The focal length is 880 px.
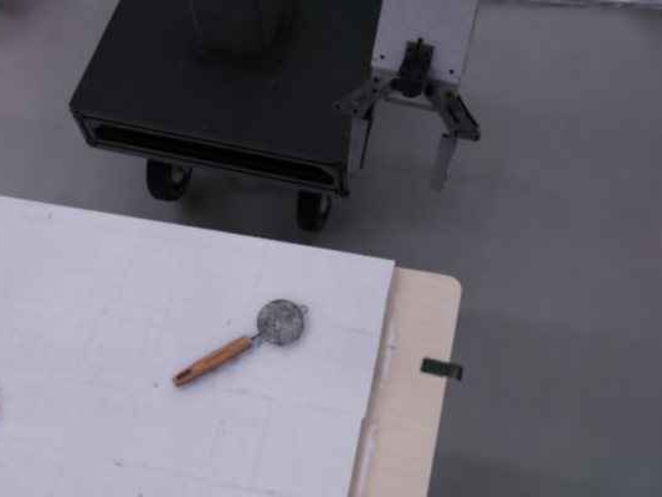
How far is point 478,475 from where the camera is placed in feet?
5.836

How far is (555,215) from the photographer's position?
2.044m

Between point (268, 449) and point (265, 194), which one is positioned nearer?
point (268, 449)

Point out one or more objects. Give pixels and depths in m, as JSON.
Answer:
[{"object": "mesh strainer", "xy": [198, 370], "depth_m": 1.227}]

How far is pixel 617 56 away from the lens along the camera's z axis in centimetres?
224.7

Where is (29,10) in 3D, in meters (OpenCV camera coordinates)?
(-0.835, -0.658, 2.430)

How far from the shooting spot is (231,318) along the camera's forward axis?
1.279 metres

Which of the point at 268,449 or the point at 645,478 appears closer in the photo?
the point at 268,449

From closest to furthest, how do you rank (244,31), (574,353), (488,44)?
(244,31)
(574,353)
(488,44)

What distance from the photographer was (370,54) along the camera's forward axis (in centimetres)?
174.0

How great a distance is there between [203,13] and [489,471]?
106.2 cm

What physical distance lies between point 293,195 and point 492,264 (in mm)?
494

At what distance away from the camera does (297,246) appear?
1.328 metres

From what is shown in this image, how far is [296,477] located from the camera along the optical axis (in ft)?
3.830

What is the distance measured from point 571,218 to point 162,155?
0.940 metres

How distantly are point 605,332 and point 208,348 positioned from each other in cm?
100.4

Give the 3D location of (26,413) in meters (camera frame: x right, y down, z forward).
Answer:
(-0.426, 0.230, 1.229)

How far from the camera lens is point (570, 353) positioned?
1.887m
